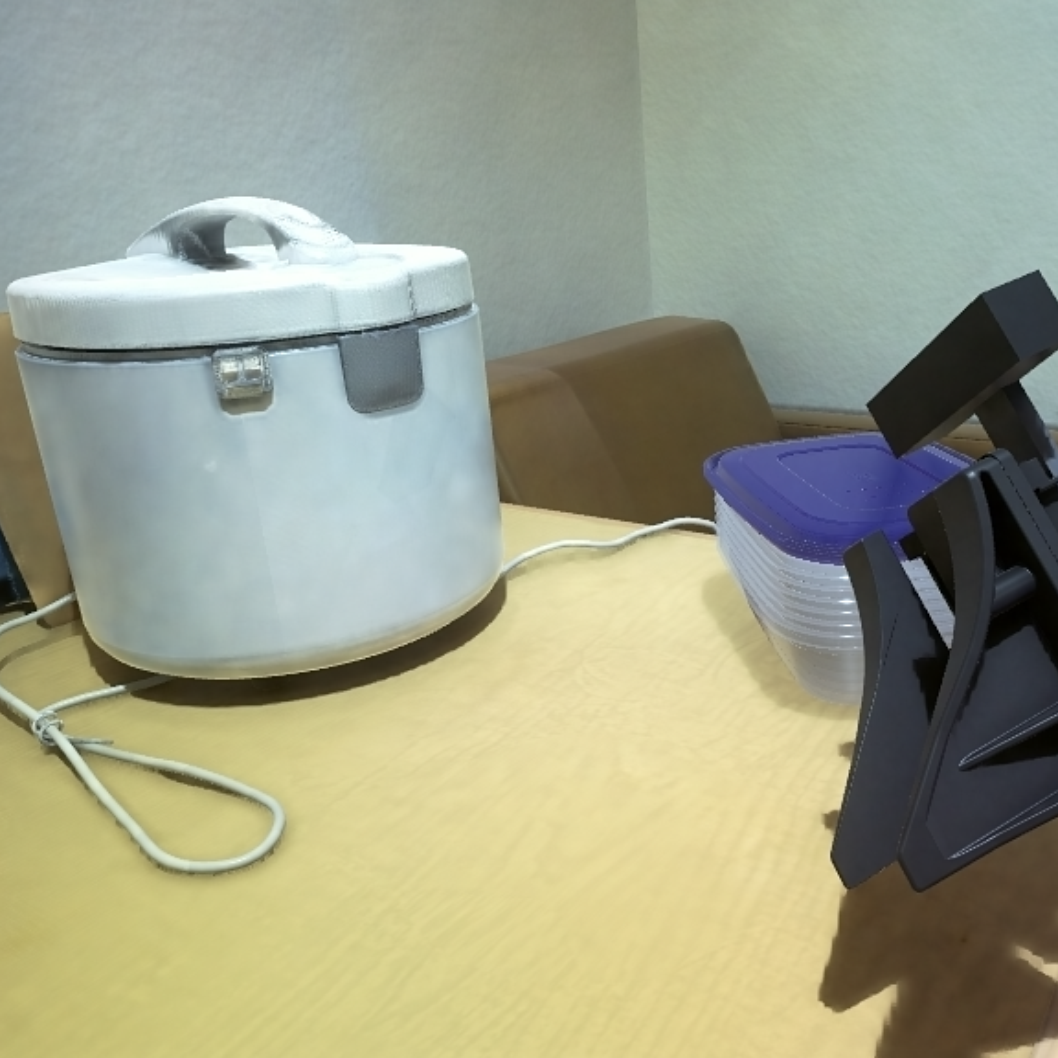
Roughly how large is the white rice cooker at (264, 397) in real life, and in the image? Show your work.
True size ≈ 28.6 cm
Opposite edges: (215, 200), (331, 666)
Size in pixels = √((331 - 215)² + (666 - 200)²) = 480 px
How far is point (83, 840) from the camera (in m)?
0.505
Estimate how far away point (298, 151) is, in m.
1.120
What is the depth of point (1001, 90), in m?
1.371
